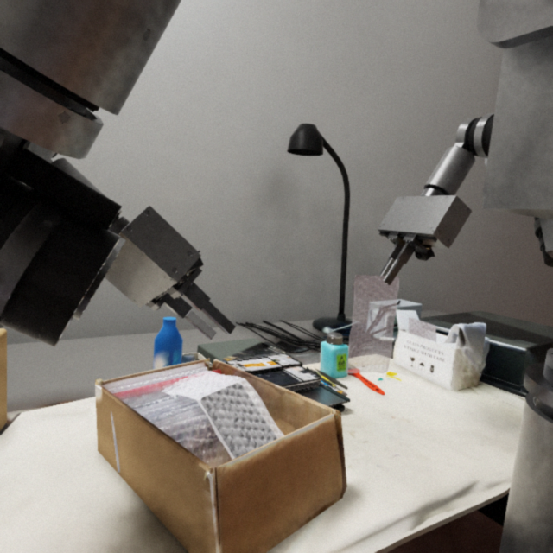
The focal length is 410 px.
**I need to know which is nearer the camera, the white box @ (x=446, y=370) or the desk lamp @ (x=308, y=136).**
white box

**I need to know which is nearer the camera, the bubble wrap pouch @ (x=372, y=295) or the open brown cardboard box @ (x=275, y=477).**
open brown cardboard box

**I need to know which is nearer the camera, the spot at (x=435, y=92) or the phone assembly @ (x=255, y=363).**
phone assembly @ (x=255, y=363)

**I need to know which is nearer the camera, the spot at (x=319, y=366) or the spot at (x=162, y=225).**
spot at (x=162, y=225)

